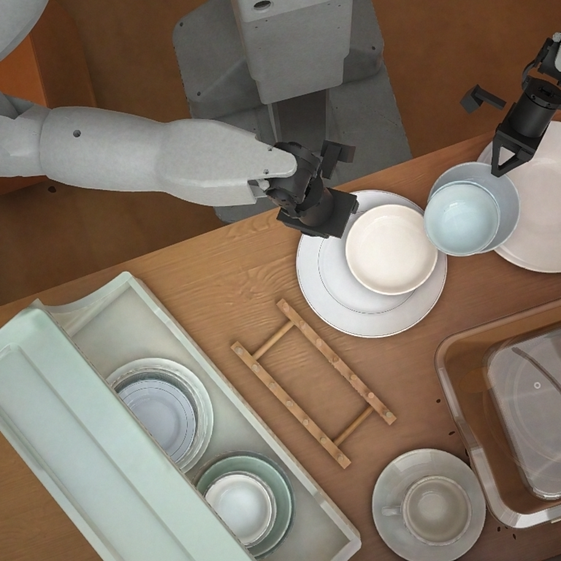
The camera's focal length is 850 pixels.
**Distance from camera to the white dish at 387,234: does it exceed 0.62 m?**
Yes.

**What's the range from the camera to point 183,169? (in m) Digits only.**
1.06

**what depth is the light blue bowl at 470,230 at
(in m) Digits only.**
1.36

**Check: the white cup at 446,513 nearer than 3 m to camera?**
Yes.

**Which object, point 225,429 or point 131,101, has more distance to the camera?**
point 131,101

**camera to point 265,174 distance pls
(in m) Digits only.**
1.05

